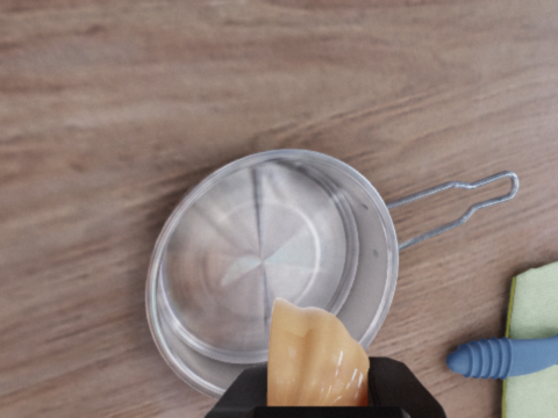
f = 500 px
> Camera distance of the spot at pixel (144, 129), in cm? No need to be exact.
About 19 cm
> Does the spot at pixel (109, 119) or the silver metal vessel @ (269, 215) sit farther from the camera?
The silver metal vessel @ (269, 215)
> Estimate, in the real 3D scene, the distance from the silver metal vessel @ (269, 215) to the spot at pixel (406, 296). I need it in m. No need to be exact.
About 0.09 m
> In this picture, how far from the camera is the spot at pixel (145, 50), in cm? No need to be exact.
About 18 cm
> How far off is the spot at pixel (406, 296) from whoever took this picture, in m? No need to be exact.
About 0.25 m
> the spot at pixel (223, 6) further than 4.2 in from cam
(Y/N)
Y
